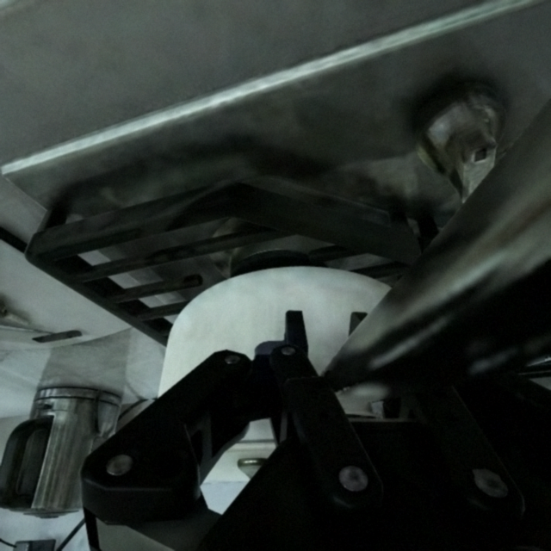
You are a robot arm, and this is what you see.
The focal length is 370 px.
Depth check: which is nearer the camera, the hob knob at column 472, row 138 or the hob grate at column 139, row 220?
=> hob knob
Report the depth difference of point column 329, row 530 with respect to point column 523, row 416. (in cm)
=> -3.9
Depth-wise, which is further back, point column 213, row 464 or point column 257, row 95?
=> point column 257, row 95
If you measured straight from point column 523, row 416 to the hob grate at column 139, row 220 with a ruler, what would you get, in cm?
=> 20.0
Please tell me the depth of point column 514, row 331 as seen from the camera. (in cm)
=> 3.7
